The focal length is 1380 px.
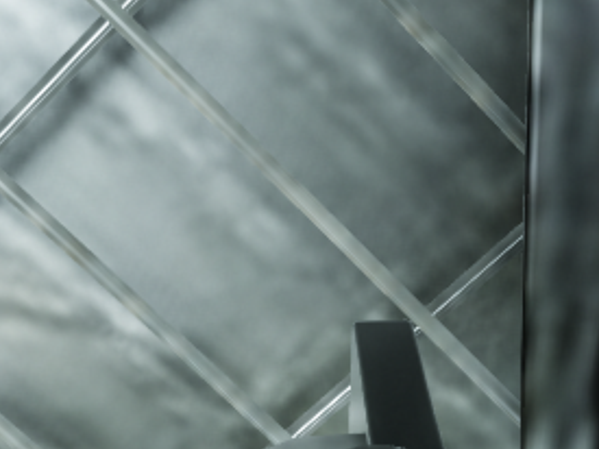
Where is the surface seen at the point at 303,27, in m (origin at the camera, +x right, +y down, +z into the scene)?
(0.001, -0.028, 0.201)

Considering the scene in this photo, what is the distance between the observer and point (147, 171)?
0.21 m

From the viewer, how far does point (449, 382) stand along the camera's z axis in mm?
222

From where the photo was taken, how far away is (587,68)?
16.5 centimetres

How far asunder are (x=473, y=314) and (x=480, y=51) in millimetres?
42

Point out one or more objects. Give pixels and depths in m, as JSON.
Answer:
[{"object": "metal utensil", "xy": [578, 166], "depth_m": 0.168}]

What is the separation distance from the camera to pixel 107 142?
0.21m

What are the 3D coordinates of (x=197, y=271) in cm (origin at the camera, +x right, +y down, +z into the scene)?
(-1.6, 0.7, 21.5)

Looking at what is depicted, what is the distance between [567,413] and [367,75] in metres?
0.06

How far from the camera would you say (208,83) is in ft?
0.67

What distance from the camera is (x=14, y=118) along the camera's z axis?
18.3 cm

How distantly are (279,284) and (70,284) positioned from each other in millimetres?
33

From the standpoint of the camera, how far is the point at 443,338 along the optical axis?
0.19 meters

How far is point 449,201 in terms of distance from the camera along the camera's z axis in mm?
210

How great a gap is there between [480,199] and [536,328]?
3.9cm
